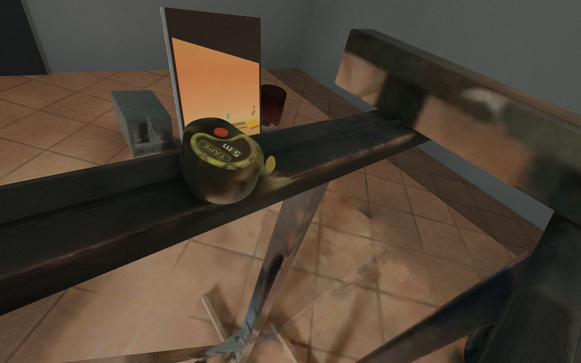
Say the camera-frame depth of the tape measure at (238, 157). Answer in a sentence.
In this image, the depth of the tape measure at (238, 157) is roughly 7.1 in.

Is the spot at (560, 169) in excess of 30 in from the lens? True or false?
false

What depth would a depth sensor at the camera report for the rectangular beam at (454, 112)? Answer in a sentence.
The distance between the lens and the rectangular beam at (454, 112) is 12.5 in.

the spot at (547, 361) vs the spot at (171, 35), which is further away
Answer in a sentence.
Depth comparison of the spot at (547, 361) and the spot at (171, 35): the farther is the spot at (171, 35).

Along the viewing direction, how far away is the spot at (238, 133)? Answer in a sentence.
From where the picture was taken, the spot at (238, 133) is about 8.1 in away.

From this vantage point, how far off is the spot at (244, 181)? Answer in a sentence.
The depth of the spot at (244, 181) is 7.0 in.

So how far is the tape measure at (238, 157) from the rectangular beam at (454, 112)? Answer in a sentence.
As the crow flies, the tape measure at (238, 157) to the rectangular beam at (454, 112) is 11.0 in.

